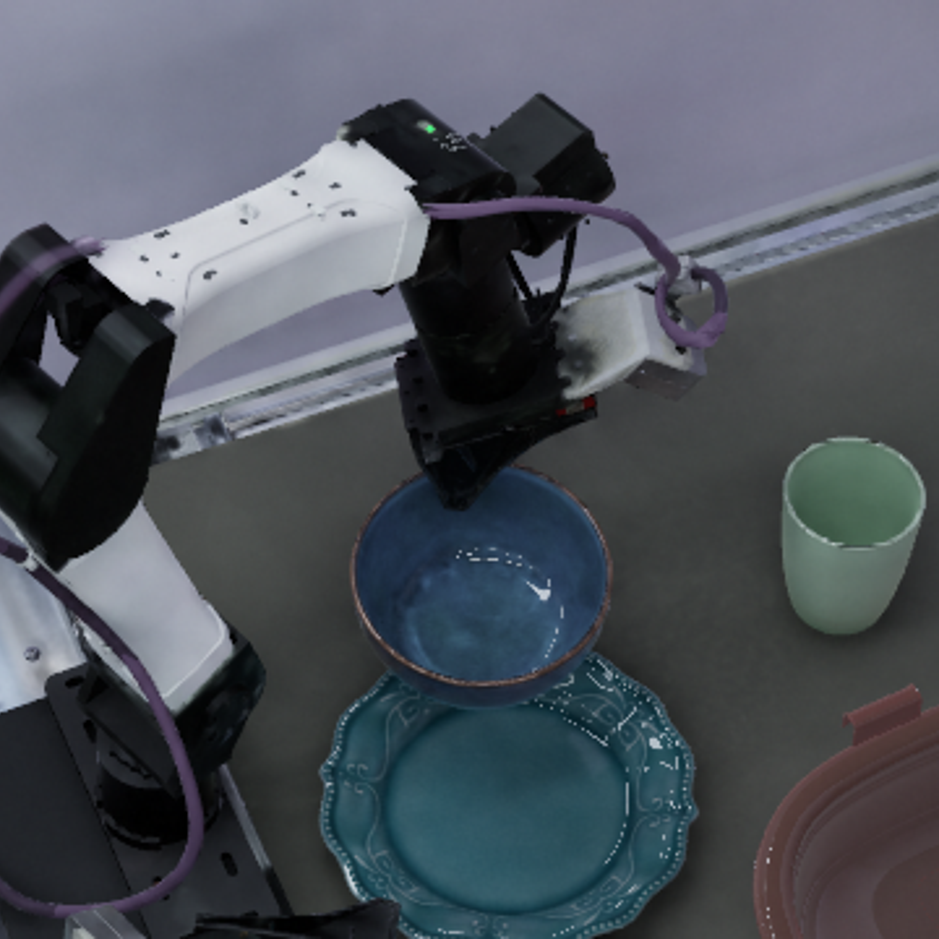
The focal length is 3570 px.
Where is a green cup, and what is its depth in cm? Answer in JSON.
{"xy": [838, 494], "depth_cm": 205.5}
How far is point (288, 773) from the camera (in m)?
2.006
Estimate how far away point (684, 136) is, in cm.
222.8
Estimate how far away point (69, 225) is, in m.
2.060
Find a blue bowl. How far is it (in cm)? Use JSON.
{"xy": [528, 593], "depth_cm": 197.9}
